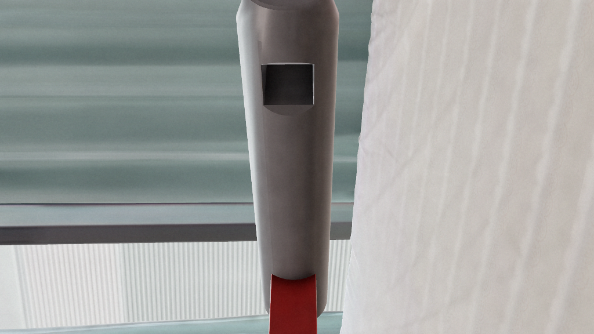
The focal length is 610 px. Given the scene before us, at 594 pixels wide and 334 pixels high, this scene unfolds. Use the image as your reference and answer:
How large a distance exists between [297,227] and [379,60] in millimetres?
1145

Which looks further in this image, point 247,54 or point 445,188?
point 445,188

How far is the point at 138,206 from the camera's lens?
1929 mm

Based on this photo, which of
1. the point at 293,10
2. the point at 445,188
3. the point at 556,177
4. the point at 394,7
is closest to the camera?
the point at 293,10

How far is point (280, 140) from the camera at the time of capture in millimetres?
84

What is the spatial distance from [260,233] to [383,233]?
110.9 centimetres

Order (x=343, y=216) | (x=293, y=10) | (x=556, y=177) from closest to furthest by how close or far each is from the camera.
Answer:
1. (x=293, y=10)
2. (x=556, y=177)
3. (x=343, y=216)

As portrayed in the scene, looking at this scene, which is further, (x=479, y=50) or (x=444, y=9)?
(x=444, y=9)

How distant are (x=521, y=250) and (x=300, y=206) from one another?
633mm

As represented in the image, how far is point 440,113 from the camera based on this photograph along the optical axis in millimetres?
903

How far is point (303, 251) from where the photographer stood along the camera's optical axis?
10.3cm

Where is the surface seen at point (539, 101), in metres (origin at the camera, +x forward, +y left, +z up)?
(0.633, -0.250, 0.068)

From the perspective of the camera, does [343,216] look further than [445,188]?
Yes

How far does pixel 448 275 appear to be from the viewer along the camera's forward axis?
87.5 centimetres

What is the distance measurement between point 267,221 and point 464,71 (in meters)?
0.77

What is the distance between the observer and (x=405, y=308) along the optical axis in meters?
1.06

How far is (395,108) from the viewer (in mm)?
1112

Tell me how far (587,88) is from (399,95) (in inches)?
21.41

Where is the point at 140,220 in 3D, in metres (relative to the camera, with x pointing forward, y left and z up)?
(1.855, 0.472, -0.160)

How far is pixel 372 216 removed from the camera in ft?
4.15

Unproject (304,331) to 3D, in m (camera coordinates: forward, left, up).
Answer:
(0.101, -0.001, -0.027)

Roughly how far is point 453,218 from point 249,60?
815 millimetres

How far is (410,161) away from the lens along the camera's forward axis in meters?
1.03
